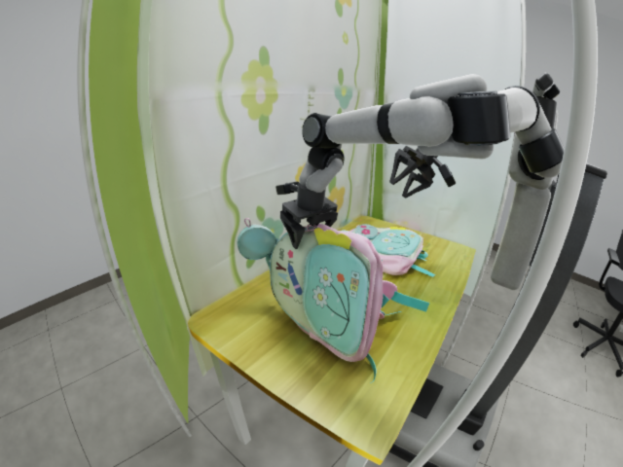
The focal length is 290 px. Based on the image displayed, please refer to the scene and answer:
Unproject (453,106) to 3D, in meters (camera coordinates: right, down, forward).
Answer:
(0.182, -0.163, 0.316)

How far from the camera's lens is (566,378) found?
1147 millimetres

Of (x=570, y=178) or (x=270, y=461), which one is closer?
(x=570, y=178)

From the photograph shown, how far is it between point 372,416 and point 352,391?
0.071 metres

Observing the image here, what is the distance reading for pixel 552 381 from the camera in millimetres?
1158

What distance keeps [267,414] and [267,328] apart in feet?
2.490

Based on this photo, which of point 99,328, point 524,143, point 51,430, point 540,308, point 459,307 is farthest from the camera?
point 459,307

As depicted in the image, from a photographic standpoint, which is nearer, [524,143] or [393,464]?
[524,143]

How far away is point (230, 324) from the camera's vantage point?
27.23 inches

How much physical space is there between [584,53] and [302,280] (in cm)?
62.0

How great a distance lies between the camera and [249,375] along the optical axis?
0.553 metres

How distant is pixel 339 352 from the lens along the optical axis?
0.593 meters

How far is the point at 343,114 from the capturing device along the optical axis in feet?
1.483

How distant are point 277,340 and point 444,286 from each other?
22.31 inches

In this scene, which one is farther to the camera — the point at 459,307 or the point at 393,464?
the point at 459,307

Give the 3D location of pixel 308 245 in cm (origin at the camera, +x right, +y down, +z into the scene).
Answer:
(-0.7, 2.6, 61.9)

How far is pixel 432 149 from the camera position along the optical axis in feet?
1.183

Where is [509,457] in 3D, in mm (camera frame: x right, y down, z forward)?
(916, 1037, 822)

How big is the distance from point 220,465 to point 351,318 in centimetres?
97.6

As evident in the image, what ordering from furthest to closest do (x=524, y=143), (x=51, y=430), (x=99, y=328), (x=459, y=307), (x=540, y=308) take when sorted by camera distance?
(x=459, y=307), (x=99, y=328), (x=51, y=430), (x=540, y=308), (x=524, y=143)

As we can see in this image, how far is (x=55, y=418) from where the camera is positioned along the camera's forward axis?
83.0 centimetres

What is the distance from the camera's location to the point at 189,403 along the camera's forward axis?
3.754ft

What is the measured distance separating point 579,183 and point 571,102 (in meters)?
0.052
